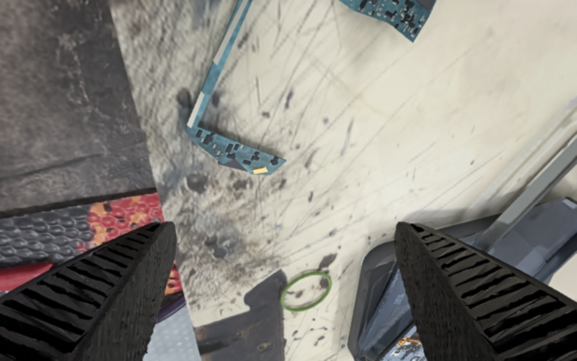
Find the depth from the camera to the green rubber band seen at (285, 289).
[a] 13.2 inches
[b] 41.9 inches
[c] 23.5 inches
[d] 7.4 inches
[d]
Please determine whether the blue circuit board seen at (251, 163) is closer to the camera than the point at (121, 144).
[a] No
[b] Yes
[b]
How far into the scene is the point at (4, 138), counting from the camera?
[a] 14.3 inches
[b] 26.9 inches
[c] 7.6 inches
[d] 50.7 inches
[c]
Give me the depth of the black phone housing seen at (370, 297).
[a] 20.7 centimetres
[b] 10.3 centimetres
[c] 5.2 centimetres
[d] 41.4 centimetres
[a]
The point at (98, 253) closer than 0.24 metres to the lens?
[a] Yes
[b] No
[a]
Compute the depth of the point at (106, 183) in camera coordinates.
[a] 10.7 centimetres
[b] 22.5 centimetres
[b]
